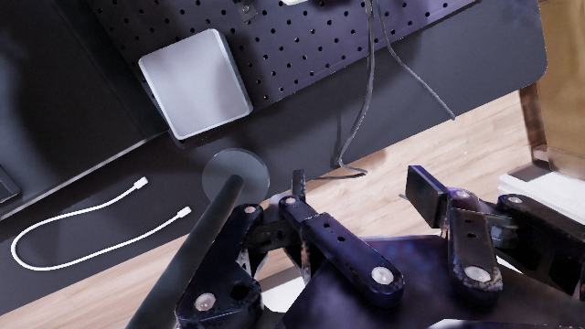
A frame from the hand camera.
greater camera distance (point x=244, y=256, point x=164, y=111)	Point x=164, y=111.
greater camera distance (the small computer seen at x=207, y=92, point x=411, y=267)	The small computer seen at x=207, y=92.
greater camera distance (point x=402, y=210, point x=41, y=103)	Point x=402, y=210.
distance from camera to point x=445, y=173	122.3 centimetres.
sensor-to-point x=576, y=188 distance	98.4 centimetres.
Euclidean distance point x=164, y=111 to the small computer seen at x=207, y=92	6.7 centimetres.
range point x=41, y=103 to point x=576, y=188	154.3 centimetres.
